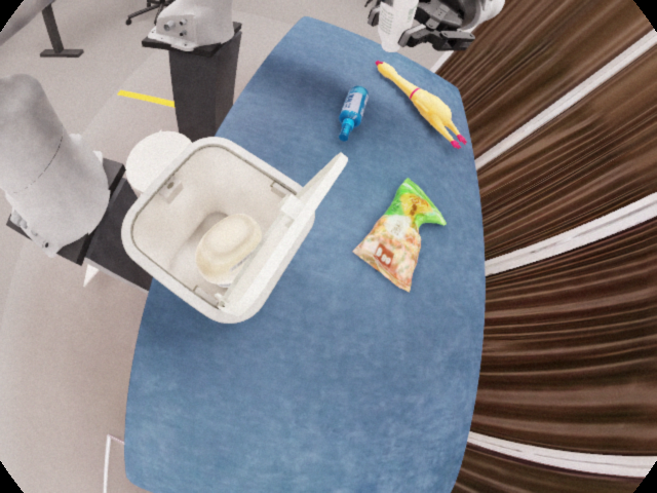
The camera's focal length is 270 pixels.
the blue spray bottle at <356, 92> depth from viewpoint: 50.0 centimetres
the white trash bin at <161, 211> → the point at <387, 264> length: 33.8 centimetres
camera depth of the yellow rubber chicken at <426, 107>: 57.7 centimetres
